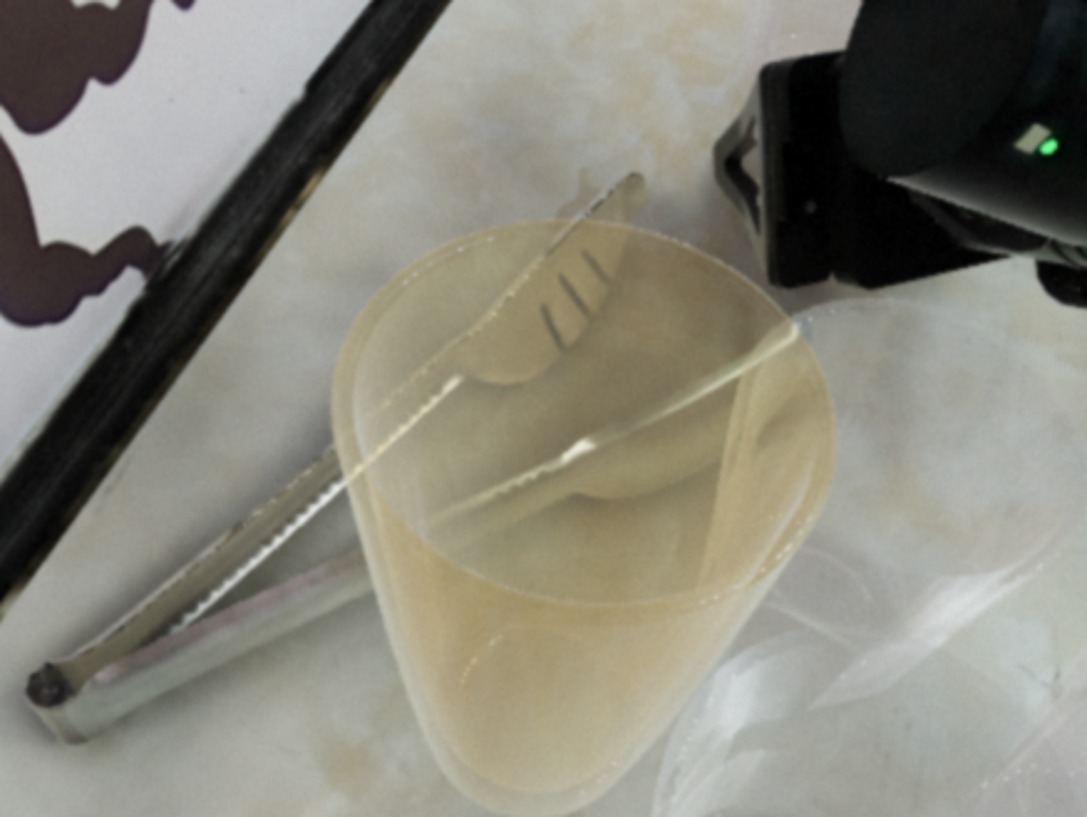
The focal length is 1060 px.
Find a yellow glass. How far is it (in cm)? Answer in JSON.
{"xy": [564, 597], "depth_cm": 29.1}
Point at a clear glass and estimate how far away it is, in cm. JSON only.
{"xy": [815, 776], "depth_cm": 26.0}
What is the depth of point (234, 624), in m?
0.272
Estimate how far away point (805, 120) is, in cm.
31.2
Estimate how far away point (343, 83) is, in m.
0.459
